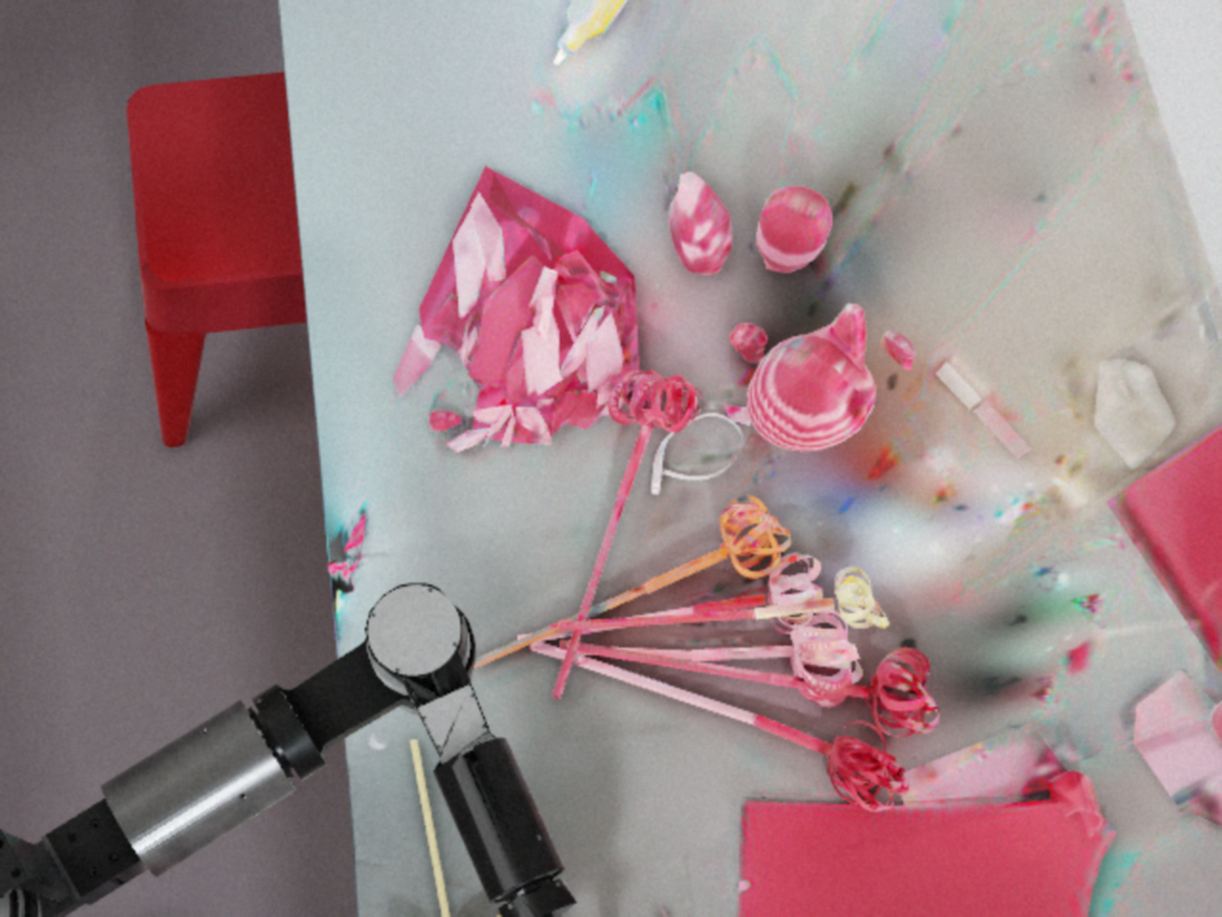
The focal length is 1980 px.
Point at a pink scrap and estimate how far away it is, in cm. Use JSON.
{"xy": [1158, 732], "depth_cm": 192.6}
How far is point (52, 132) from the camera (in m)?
2.850
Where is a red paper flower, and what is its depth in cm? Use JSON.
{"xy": [894, 707], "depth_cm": 183.8}
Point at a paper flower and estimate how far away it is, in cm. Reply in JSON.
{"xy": [560, 627], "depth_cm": 189.2}
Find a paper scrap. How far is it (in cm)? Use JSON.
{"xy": [516, 293], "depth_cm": 198.0}
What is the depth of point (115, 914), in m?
2.537
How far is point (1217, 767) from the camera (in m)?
1.920
